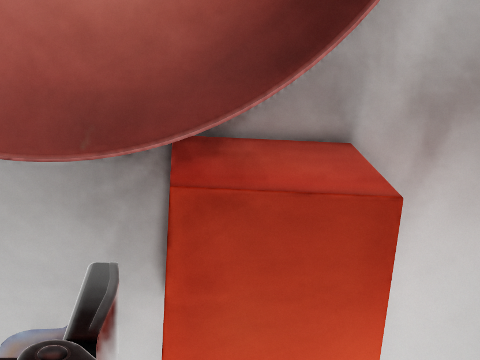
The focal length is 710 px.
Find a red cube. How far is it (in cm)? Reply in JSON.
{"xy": [244, 300], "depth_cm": 17.2}
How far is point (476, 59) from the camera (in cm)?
20.7
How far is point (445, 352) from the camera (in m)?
0.23
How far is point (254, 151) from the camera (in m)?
0.20
